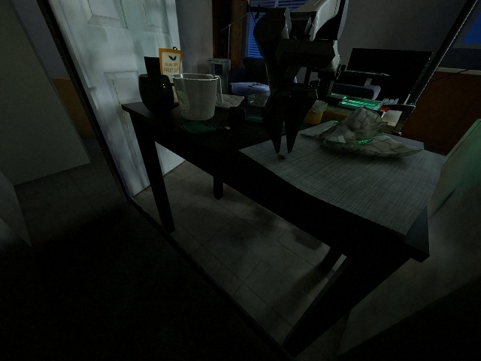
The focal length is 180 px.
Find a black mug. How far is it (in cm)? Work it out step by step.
Pixel: (159, 94)
Opposite edges: (140, 96), (172, 88)
Apparent span = √((172 − 140)² + (96 − 88)²) = 33 px
True span ≈ 10.3 cm
Depth = focal length × true span / apparent span = 180 × 10.3 / 33 = 56.2 cm
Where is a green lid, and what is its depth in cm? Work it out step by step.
Pixel: (198, 130)
Opposite edges: (183, 130), (214, 125)
Apparent span = √((214 − 183)² + (130 − 125)²) = 31 px
True span ≈ 9.1 cm
Depth = focal length × true span / apparent span = 180 × 9.1 / 31 = 52.8 cm
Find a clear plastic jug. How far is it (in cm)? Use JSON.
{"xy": [193, 92], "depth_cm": 50.5}
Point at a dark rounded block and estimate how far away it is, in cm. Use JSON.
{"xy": [240, 113], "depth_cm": 56.1}
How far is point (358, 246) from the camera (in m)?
0.29
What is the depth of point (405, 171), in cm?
39.0
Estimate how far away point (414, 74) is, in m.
0.96
